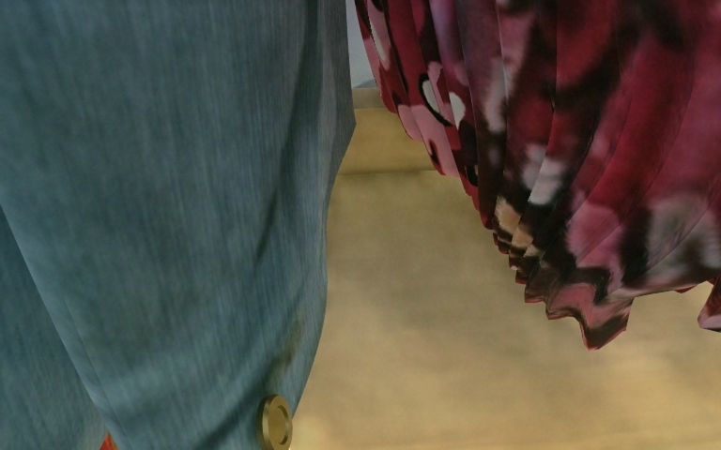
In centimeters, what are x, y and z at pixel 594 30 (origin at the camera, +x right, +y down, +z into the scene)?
(5.3, -4.4, 16.3)

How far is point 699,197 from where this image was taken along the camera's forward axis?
15.4 cm

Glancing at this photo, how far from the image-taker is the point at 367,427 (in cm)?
30.4

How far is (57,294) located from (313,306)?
5.10 inches

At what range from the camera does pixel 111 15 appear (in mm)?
89

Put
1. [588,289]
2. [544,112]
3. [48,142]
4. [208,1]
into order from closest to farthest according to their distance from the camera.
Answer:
[48,142], [208,1], [544,112], [588,289]

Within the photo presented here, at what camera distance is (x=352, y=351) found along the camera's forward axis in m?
0.33

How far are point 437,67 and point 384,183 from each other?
13.0cm

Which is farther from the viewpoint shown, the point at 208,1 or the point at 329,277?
the point at 329,277

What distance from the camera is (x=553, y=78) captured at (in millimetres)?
189

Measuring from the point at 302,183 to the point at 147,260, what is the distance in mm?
79

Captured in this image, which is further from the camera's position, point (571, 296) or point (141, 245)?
point (571, 296)

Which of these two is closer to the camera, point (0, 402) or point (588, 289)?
point (0, 402)

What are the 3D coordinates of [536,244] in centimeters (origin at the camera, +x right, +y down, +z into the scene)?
(5.7, 0.6, 23.5)

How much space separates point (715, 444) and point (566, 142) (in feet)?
0.61

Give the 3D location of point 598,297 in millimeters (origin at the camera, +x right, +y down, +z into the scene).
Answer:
(67, 20, 202)

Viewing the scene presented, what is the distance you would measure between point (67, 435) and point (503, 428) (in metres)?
0.18

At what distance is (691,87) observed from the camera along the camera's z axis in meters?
0.14

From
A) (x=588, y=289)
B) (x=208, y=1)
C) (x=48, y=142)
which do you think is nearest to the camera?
(x=48, y=142)

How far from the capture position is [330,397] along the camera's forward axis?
0.31m

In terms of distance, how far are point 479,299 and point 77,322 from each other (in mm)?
262

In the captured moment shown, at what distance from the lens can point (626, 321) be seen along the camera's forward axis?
0.861 ft

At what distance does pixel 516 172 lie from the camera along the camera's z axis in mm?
233
